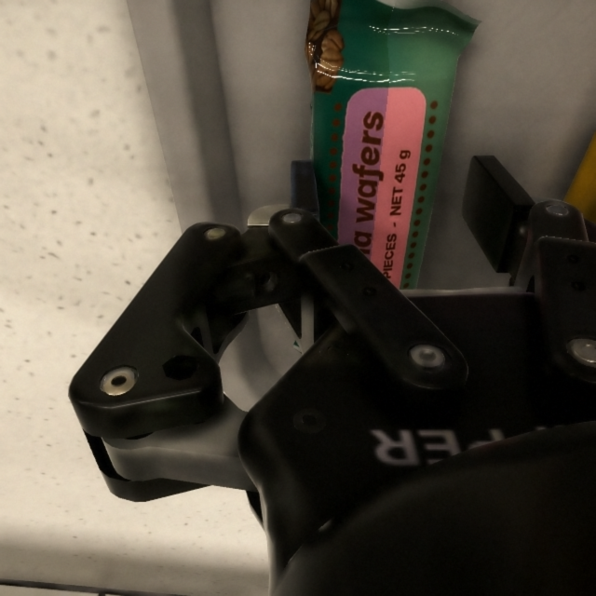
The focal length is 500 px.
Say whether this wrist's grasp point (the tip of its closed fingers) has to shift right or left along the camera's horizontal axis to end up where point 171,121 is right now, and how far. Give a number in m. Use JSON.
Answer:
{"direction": "left", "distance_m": 0.067}

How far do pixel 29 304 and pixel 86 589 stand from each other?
0.858 ft

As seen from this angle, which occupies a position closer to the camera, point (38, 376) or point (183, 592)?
point (38, 376)

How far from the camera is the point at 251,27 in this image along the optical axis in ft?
0.482

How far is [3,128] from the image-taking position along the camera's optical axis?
6.48 inches

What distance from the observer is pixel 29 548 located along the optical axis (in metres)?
0.325

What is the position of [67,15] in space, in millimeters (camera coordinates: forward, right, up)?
(146, -68, 83)

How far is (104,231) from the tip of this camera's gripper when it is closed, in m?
0.107

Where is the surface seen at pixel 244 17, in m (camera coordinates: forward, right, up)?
(0.145, -0.016, 0.082)

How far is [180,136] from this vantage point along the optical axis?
0.149 m

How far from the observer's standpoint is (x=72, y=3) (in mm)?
144

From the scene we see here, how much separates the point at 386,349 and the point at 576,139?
14.0 centimetres

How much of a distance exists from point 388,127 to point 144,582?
0.364 m

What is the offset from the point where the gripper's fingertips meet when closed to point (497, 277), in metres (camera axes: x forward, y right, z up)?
(0.039, 0.053, -0.030)

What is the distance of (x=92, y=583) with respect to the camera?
359mm

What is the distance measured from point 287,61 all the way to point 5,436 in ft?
0.763

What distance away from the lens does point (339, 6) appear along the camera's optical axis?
0.134 meters

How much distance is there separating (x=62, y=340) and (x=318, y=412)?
179mm

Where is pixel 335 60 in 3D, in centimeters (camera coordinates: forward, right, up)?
(13.5, 1.0, 6.5)

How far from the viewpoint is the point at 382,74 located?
0.448 feet

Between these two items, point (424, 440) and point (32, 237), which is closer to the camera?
point (424, 440)

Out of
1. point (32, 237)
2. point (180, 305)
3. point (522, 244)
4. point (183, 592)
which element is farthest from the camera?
point (183, 592)

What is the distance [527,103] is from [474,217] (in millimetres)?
44

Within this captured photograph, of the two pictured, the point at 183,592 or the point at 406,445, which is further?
the point at 183,592

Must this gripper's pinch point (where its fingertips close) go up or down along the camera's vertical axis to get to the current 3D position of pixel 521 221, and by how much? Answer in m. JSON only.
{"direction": "down", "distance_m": 0.019}

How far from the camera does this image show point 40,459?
270 mm

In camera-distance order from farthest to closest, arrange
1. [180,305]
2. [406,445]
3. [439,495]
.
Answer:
[180,305]
[406,445]
[439,495]
